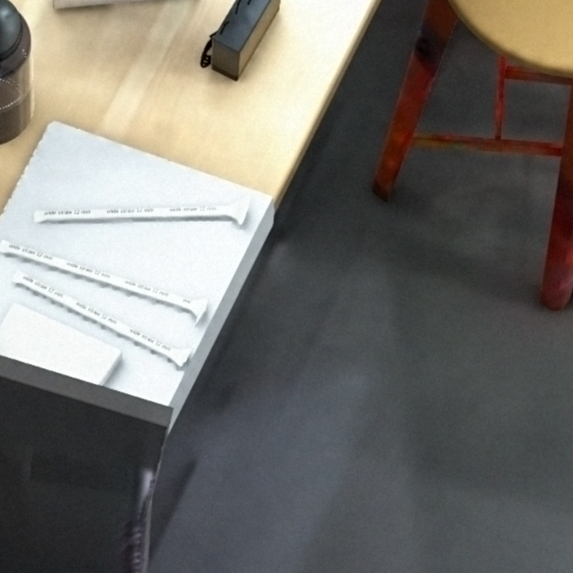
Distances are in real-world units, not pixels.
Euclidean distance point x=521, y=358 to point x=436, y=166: 0.28 m
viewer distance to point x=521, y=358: 5.31 m
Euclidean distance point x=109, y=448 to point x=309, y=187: 2.06 m
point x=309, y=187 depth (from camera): 5.38 m
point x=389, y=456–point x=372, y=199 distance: 0.35 m
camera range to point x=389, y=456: 5.26 m
